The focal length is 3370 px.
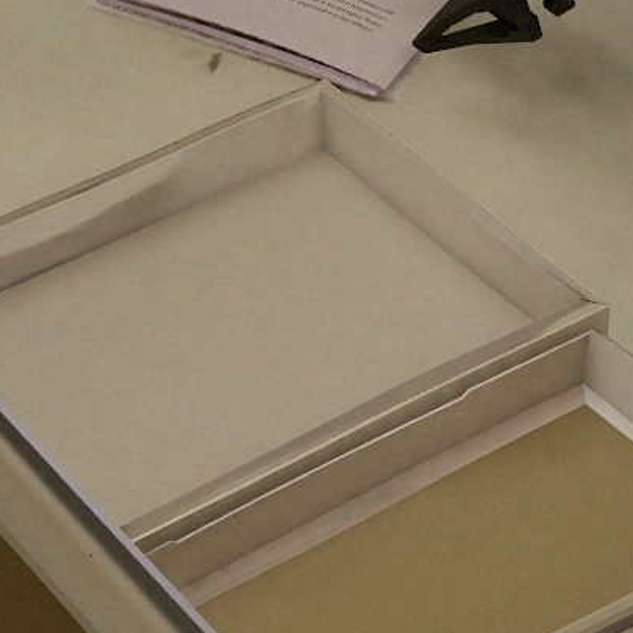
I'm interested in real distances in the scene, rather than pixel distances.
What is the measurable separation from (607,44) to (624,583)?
20.63 inches

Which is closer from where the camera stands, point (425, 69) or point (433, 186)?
point (433, 186)

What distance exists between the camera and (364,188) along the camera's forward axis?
84.37 inches

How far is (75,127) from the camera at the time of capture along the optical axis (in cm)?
218.3

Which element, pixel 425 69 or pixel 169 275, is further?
pixel 425 69

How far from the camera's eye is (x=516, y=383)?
1963 mm

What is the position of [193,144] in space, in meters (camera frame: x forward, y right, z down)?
(2.100, -0.077, -0.107)

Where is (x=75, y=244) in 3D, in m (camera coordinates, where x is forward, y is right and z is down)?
(2.072, -0.148, -0.044)

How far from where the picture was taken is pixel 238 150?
2127mm

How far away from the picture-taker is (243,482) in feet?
6.12

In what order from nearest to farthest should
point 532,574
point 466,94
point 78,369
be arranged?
1. point 532,574
2. point 78,369
3. point 466,94

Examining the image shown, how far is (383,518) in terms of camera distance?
75.20 inches

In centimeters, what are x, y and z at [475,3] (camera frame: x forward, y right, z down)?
(211.6, 10.0, -19.7)

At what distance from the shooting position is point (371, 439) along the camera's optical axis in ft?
6.29

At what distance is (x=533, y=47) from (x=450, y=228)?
0.780ft

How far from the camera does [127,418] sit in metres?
1.97

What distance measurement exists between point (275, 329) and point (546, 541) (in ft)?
0.78

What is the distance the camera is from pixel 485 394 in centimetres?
194.8

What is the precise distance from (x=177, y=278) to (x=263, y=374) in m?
0.10

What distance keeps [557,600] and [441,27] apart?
1.480 ft

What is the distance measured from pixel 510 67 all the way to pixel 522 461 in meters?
0.39

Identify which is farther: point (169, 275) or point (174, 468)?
point (169, 275)

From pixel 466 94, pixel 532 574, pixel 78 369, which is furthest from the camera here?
pixel 466 94
